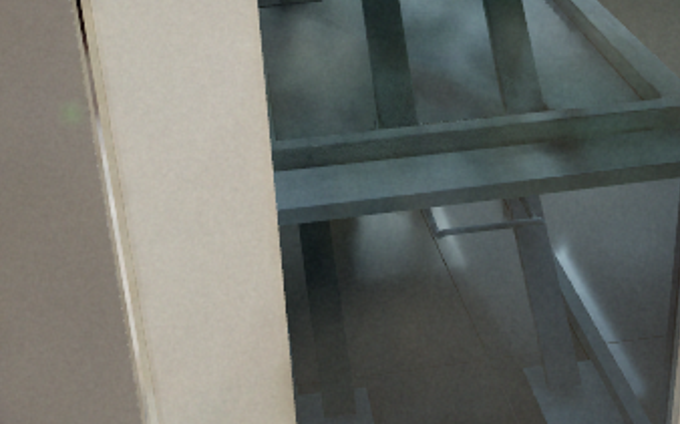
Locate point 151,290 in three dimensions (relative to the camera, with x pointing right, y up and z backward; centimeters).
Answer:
(-8.5, -3.5, -49.4)

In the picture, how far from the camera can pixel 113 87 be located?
443 mm

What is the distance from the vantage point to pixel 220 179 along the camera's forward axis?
0.486m

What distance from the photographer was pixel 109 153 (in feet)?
1.529

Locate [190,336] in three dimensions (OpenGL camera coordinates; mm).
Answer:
(-70, -58, -515)

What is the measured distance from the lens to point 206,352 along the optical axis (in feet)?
1.716

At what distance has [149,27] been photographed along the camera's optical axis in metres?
0.439

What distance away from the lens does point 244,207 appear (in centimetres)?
49.8

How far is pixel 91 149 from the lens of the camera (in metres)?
0.452

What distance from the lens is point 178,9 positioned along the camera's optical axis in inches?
17.38

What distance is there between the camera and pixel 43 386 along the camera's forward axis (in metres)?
0.508

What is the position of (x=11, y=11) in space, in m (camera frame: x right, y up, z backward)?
(-0.129, 0.079, -0.419)

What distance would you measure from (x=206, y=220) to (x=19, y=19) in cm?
12.5

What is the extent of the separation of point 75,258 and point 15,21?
11.1 cm
